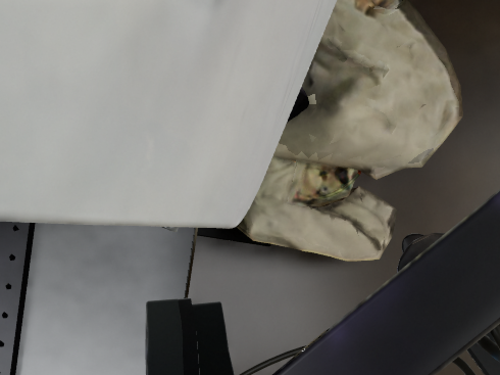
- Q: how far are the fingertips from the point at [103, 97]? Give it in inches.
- About 1.6 inches
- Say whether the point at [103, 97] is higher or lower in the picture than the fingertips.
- Higher
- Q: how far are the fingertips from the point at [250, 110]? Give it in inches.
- About 5.0 inches
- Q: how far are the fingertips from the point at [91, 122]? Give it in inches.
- About 1.4 inches
